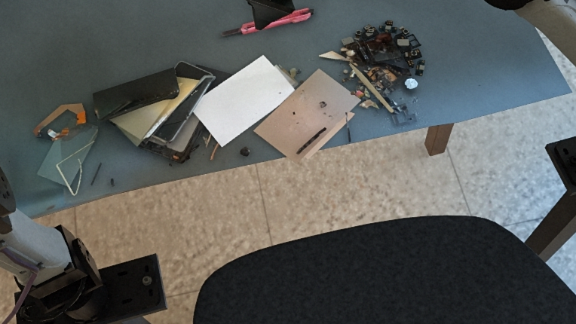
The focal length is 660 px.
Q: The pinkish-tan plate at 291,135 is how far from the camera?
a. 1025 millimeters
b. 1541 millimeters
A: a.
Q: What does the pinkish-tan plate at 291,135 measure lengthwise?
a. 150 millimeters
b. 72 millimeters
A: a.
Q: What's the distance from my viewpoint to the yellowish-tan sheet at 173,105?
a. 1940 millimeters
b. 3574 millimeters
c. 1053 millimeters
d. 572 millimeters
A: c.
